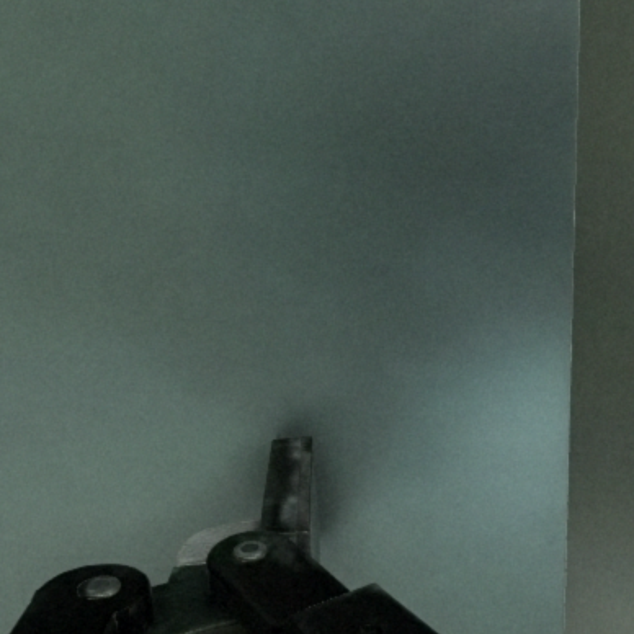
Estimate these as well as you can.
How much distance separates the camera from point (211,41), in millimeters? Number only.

144

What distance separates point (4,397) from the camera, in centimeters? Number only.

16.5

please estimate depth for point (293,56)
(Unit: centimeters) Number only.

14.4

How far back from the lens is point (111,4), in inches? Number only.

5.7

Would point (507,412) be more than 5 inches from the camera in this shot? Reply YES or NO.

YES

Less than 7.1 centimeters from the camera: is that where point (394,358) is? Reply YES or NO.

NO

